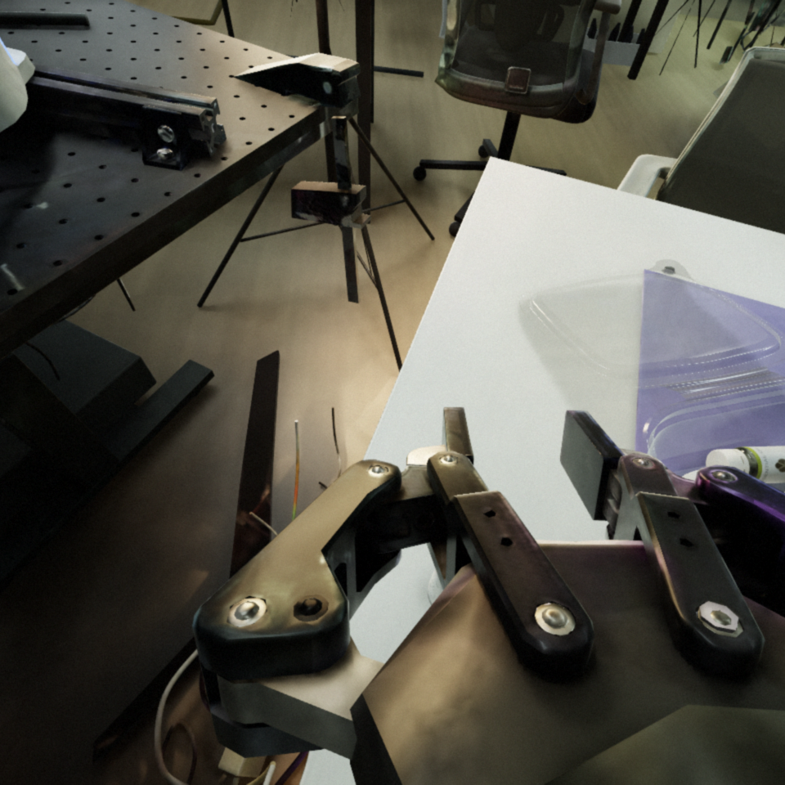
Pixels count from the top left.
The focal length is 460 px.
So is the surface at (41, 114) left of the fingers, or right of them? left
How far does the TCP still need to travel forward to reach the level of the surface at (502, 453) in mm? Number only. 115
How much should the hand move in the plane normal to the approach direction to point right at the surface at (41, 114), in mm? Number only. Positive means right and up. [-330, 151]
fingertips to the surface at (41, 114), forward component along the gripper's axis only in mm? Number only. 261
